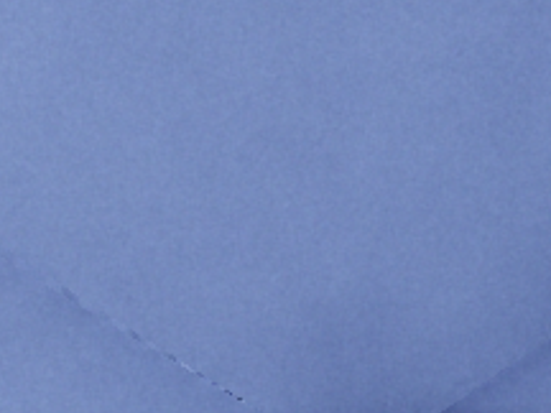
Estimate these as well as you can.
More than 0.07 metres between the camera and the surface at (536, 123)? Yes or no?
yes

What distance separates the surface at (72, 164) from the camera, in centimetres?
14.5 centimetres

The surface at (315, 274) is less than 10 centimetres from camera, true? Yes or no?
no

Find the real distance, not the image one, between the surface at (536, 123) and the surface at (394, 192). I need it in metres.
0.014 metres

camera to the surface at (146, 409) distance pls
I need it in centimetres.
16.0 centimetres

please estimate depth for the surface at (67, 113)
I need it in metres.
0.143 metres

